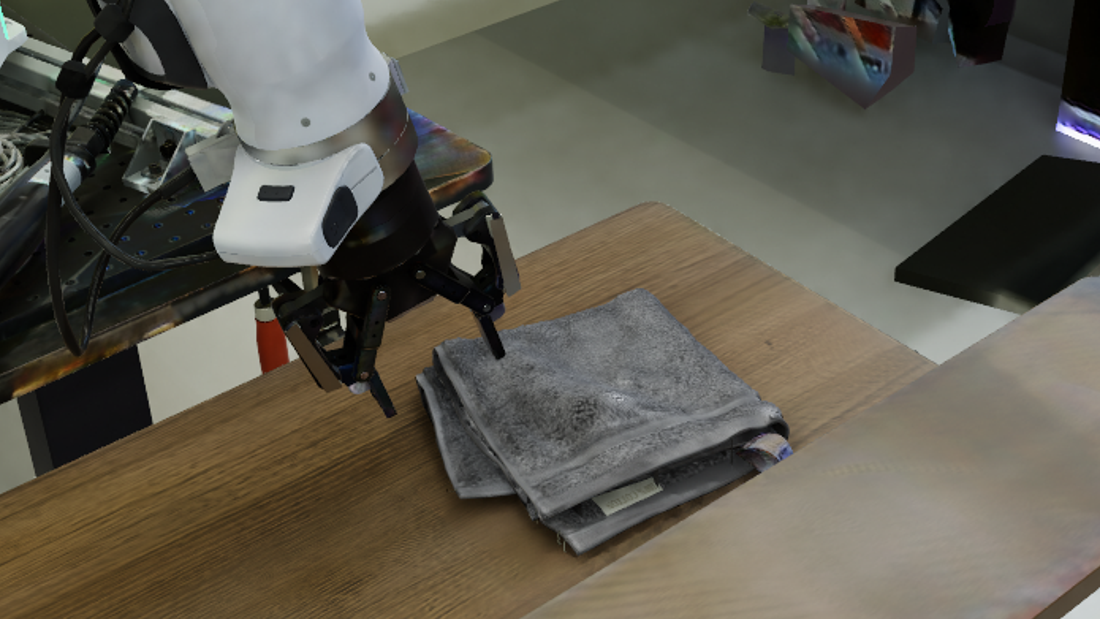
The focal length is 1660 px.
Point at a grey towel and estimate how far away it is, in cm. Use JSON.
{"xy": [543, 423], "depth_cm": 101.3}
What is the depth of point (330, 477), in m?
1.003
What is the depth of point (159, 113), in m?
1.227
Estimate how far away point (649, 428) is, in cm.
100.2
